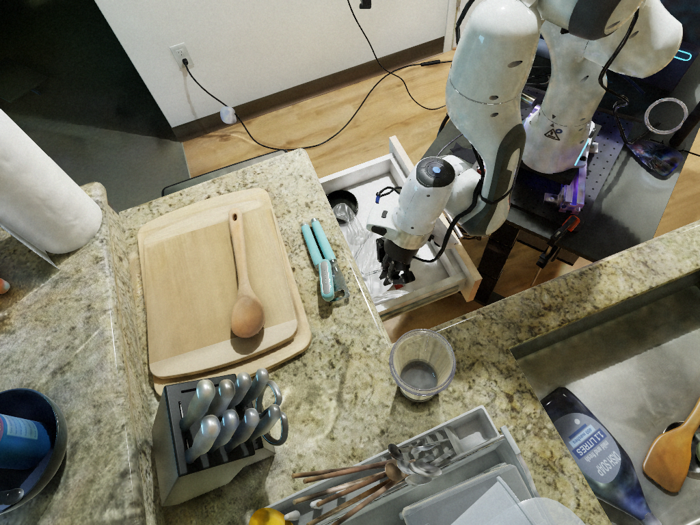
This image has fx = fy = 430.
Query: Camera-to-spot at pixel (145, 389) range, in cm?
Result: 85.1 cm
Query: If I drew a straight line from the paper towel roll seen at (46, 204) to the teal utensil seen at (331, 285), how long would it be, in cm?
Result: 53.8 cm
Query: Depth check: which is nearer the camera, the spot at pixel (601, 240) or the paper towel roll seen at (46, 204)?
Result: the paper towel roll seen at (46, 204)
Query: I'm checking: the clear plastic cup seen at (413, 370) further than 50 cm from the camera? Return a boolean.
Result: true
Query: Work out how far the wooden spatula seen at (668, 445) is from the camera's viewpoint. Answer in cm.
Result: 85.8 cm
Query: How far apart, point to point, are the spot at pixel (67, 205) and the clear plastic cup seen at (413, 370), in cm?
Result: 72.2 cm
Query: I want to know how far the spot at pixel (352, 172) is from the camera. Answer in cm.
Result: 115.7 cm
